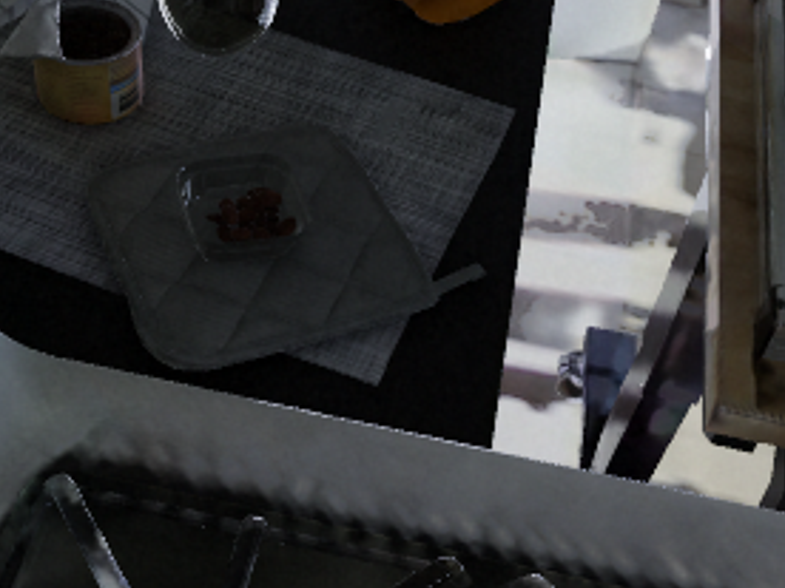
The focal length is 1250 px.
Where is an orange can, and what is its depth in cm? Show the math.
Position in the image: (35, 41)
Edges: (31, 3), (136, 107)
Size in the image = sqrt((136 - 31)^2 + (107 - 3)^2) = 148 px
True size: about 11.0 cm
Distance = focal length * true size / size in the image = 1250 * 11.0 / 148 = 92.9 cm
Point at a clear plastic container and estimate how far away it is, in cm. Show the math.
Position in the image: (220, 171)
Edges: (182, 216), (307, 198)
Size in the image = sqrt((307 - 182)^2 + (216 - 198)^2) = 126 px
True size: about 9.5 cm
Distance = focal length * true size / size in the image = 1250 * 9.5 / 126 = 94.2 cm
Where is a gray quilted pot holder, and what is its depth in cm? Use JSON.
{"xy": [280, 294], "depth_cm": 88.7}
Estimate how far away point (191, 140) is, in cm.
99.7
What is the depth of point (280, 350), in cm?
86.1
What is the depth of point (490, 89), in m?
1.09
